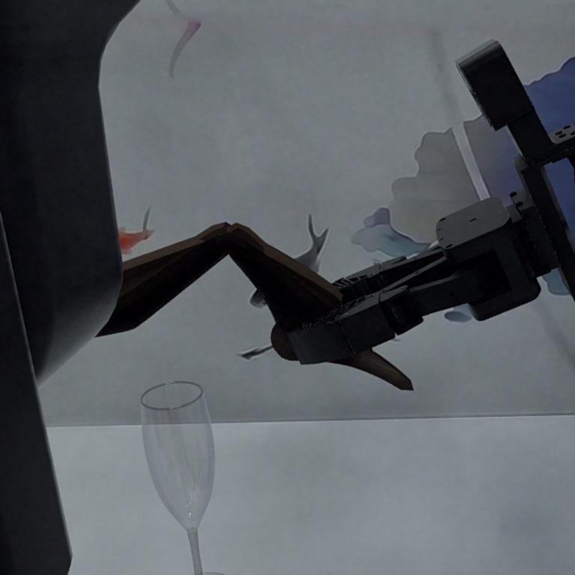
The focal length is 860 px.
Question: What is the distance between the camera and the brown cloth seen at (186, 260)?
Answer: 57.1 centimeters.

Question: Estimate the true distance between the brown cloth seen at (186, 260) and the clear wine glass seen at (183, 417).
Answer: 20.0 centimeters.

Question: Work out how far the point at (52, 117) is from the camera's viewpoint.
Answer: 27.7 centimeters.

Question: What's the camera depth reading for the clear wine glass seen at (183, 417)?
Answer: 72.3 centimeters.

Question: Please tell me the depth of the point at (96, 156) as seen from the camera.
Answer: 31.3 centimeters.

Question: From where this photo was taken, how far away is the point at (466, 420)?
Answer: 109.2 centimeters.

